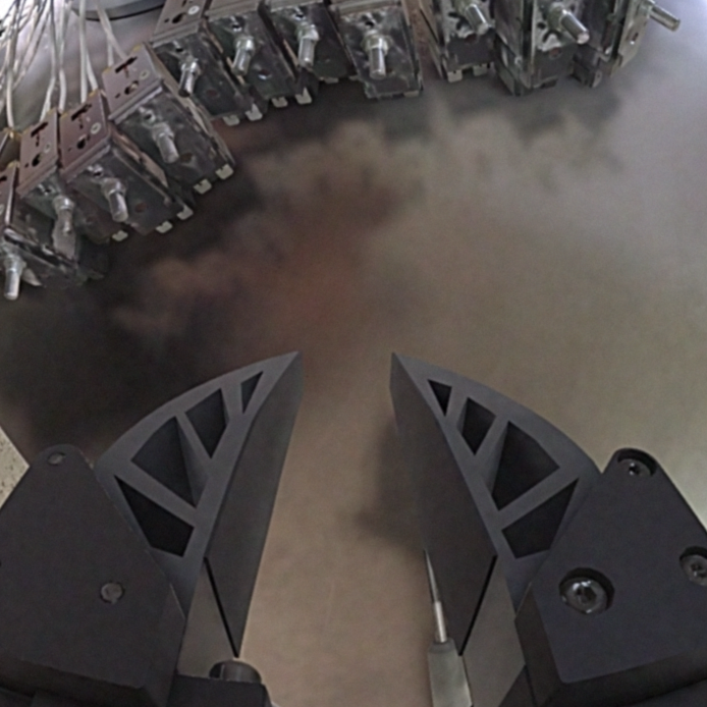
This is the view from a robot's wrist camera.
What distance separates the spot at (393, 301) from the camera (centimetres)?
18.1 cm

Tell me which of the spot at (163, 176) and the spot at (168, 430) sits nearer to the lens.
The spot at (168, 430)

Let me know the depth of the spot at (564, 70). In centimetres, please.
16.1 cm

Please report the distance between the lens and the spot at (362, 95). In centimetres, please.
20.5 cm

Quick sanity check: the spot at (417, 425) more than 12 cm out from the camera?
No

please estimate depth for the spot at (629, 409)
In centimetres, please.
15.2 cm

